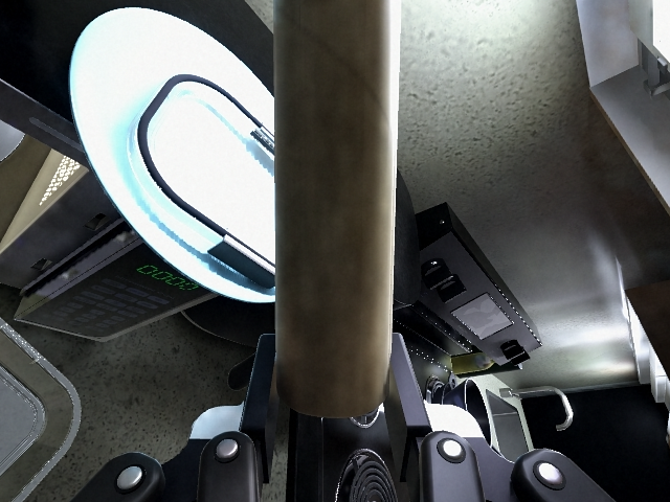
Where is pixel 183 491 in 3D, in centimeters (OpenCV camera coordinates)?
(-3.2, 5.0, 7.5)

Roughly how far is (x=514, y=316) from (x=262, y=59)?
2.777 feet

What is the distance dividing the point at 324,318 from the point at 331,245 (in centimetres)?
1.9

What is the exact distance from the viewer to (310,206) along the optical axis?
9.0 cm

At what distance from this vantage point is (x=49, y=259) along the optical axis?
0.308 m

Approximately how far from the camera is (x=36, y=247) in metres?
0.291

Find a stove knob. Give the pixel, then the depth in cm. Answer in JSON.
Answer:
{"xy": [433, 273], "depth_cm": 67.9}

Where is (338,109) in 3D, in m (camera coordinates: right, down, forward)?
(0.001, -0.034, 0.087)

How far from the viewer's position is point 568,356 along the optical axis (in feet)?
5.484

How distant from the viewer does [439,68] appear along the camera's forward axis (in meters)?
0.540

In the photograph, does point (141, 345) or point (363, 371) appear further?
point (141, 345)

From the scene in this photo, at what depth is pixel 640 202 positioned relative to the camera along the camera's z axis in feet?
2.629

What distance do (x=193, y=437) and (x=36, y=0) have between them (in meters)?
0.258

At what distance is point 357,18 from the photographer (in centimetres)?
8.6

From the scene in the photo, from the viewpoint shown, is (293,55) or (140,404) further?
(140,404)

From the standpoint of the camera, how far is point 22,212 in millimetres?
322

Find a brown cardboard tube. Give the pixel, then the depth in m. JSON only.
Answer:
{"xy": [331, 245], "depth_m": 0.090}

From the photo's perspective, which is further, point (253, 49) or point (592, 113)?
point (592, 113)

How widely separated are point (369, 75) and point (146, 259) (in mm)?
214
